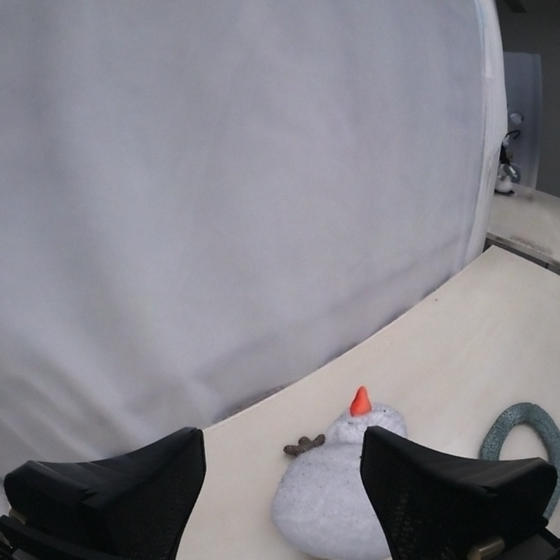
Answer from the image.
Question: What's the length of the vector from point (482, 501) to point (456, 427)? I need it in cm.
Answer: approx. 41.6 centimeters

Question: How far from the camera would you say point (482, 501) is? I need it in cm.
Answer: approx. 2.7 centimeters

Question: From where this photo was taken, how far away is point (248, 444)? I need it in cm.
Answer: approx. 35.8 centimeters

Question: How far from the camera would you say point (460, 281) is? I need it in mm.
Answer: approx. 628 millimeters

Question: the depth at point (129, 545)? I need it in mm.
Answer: approx. 31 millimeters

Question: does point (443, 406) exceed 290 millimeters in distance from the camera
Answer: yes

